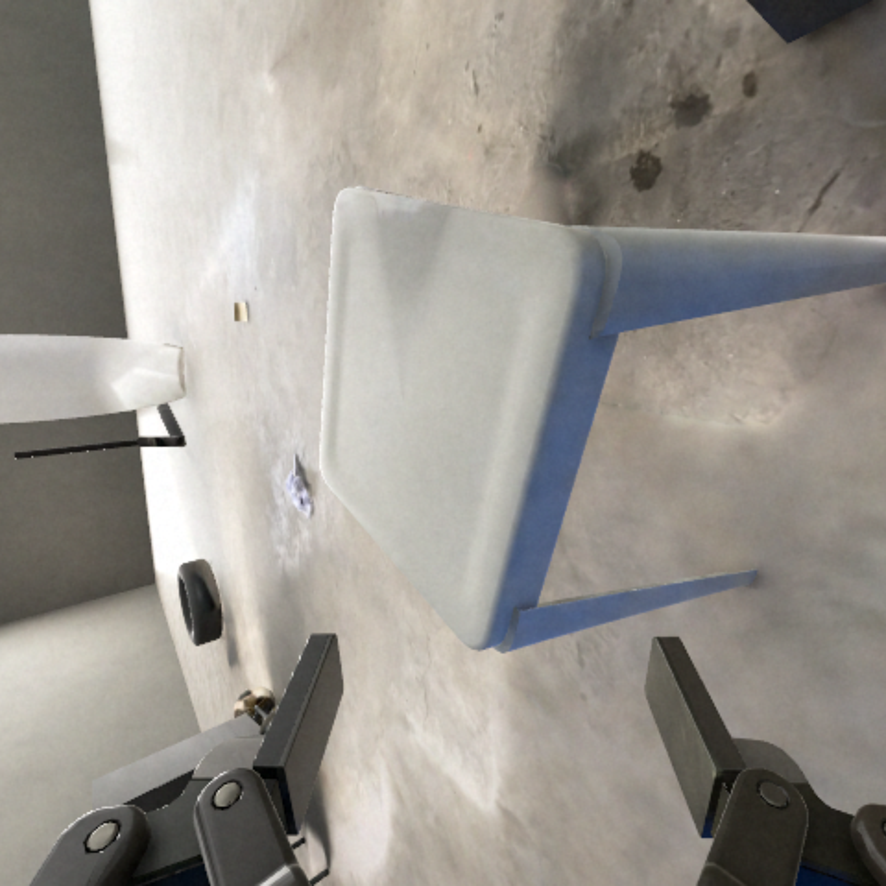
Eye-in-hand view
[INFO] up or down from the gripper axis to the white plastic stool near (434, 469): down
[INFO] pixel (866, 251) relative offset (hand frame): right: 31 centimetres / up: 11 centimetres / forward: 31 centimetres
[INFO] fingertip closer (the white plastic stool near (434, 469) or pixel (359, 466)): the white plastic stool near (434, 469)
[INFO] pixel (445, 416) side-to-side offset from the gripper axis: left: 3 centimetres
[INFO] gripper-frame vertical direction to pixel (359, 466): down
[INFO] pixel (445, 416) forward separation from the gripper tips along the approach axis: 26 centimetres
